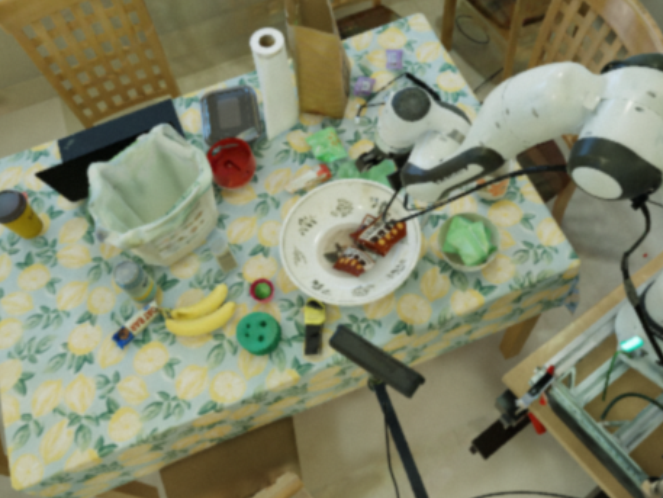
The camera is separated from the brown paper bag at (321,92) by 1.6m.
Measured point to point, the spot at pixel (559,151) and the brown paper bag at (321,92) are 0.8m apart.
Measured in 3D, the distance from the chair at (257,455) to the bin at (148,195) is 0.7m.
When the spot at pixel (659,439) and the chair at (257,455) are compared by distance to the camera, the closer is the spot at pixel (659,439).
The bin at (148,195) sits 1.5m from the camera.
